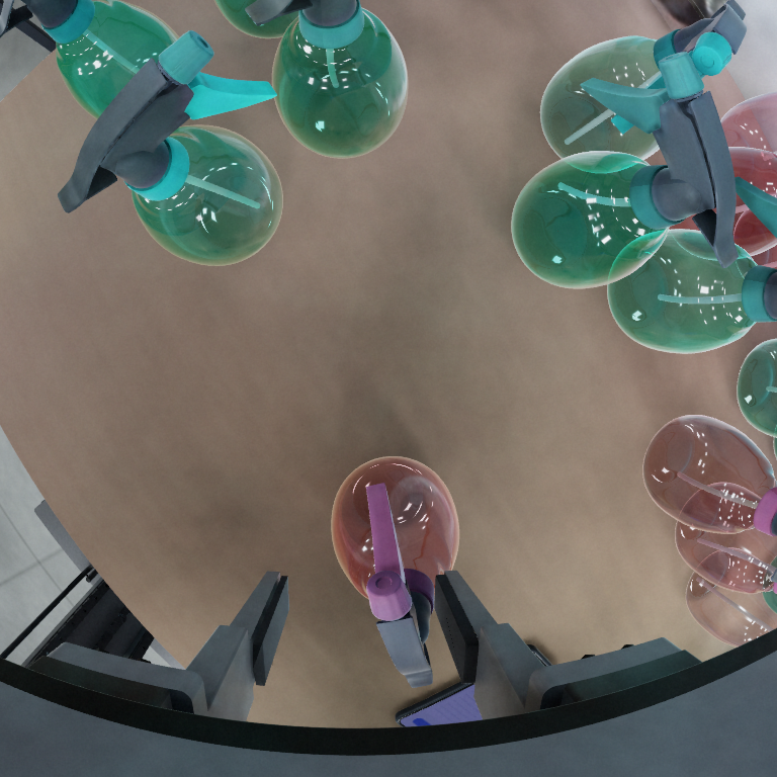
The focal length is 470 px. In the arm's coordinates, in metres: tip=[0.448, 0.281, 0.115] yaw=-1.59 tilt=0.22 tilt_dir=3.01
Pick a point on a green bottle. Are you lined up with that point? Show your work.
Green bottle: pixel (556, 220)
Going straight down, the gripper lands at: (366, 417)
Offset right in the picture ~ 0.106 m
Offset up in the picture ~ 0.132 m
Picture right, in the arm's axes = (cos(yaw), sin(yaw)) = (cos(-1.59), sin(-1.59)) = (-0.019, -1.000)
Picture up, in the arm's axes = (-sin(yaw), cos(yaw)) = (1.000, -0.019)
Move = offset right * picture right + offset up * picture up = 0.106 * (-0.019, -1.000) + 0.132 * (1.000, -0.019) = (0.130, -0.109) m
Target = tip + move = (0.448, 0.281) + (0.130, -0.109) = (0.578, 0.172) m
Length of the move = sqrt(0.130**2 + (-0.109)**2) = 0.170 m
Lined up (within 0.02 m)? 0.170 >= 0.02, so no
